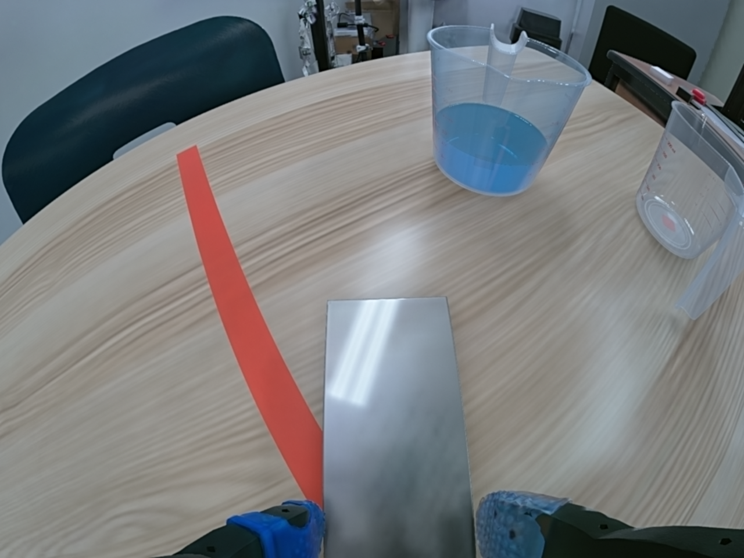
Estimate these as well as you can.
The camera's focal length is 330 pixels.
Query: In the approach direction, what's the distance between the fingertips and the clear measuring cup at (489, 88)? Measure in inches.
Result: Roughly 1.4 in ahead of the tips.
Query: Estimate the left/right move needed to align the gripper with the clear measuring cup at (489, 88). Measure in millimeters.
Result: Just about 46 mm to the right.
